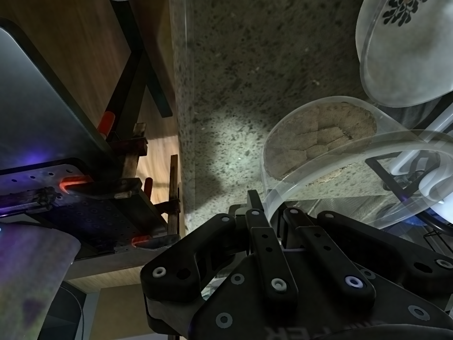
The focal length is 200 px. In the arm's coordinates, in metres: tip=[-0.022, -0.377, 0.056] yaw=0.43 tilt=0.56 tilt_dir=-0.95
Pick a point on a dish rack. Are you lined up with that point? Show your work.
Dish rack: pixel (448, 232)
Where the gripper would land: (234, 113)
Error right in the image ≈ 0.271 m
Error up in the image ≈ -0.118 m
Image right, in the arm's axes = (cos(yaw), sin(yaw)) = (cos(0.43), sin(0.43)) = (0.909, 0.417)
Image up, in the arm's axes = (-sin(yaw), cos(yaw)) = (-0.417, 0.909)
Move = error right · image right + error up · image up = 0.271 · (0.909, 0.417) + (-0.118) · (-0.417, 0.909) = (0.296, 0.006) m
Target = tip + move = (-0.022, -0.377) + (0.296, 0.006) = (0.274, -0.371) m
Length of the move = √(0.296² + 0.006²) = 0.296 m
Lined up (within 0.02 m)? 0.296 ≥ 0.02, so no
